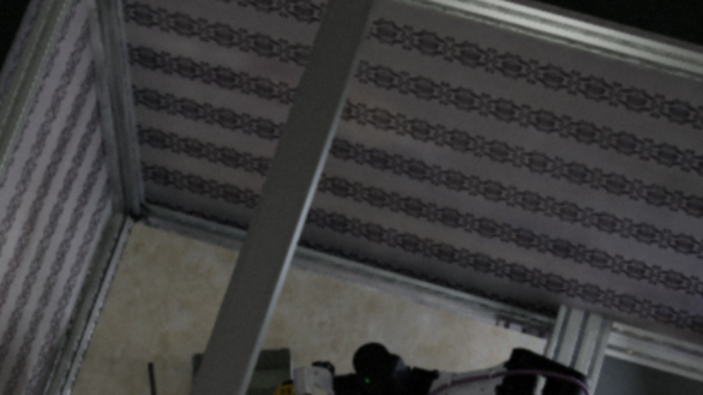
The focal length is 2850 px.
From the look of it, the spot at 463,55 is 3.95 meters from the camera.
From the look of it, the spot at 640,241 is 4.31 meters from the camera.
From the look of it, the spot at 641,167 is 4.09 meters from the camera.
From the look of it, the spot at 667,168 is 4.07 meters from the camera.
From the look of it, the spot at 37,188 is 4.10 meters from the camera.
From the look of it, the spot at 124,117 is 4.35 meters from the camera.
Along the camera's viewing axis, the spot at 377,171 is 4.36 meters out.
The 3D distance between the spot at 37,188 and the spot at 640,241 comes to 0.92 meters.
